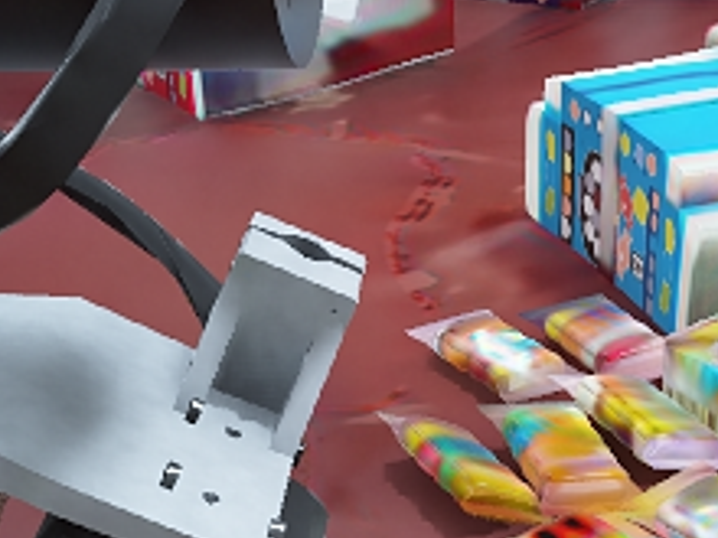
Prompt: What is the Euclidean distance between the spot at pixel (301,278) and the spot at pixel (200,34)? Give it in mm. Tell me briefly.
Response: Looks like 58 mm.

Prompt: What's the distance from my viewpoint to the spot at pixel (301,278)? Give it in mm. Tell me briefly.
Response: Roughly 273 mm from the viewpoint.

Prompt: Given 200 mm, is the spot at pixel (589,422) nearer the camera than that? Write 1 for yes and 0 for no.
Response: 0

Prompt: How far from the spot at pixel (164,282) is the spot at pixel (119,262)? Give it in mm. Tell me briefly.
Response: Just about 27 mm.

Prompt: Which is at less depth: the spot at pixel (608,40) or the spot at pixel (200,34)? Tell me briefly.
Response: I'd say the spot at pixel (200,34).

